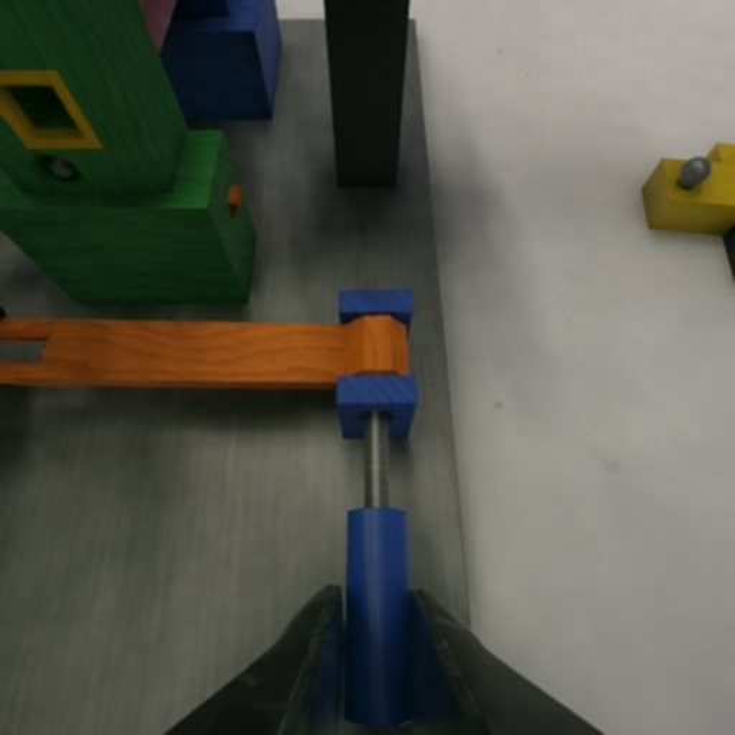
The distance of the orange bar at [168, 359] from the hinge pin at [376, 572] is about 0.075 meters.
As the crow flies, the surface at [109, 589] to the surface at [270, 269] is 0.110 meters.
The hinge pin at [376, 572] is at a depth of 0.096 meters.
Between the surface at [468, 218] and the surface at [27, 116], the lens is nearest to the surface at [27, 116].
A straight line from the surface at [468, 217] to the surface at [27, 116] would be 0.146 meters long.
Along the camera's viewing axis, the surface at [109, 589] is 0.119 meters out.
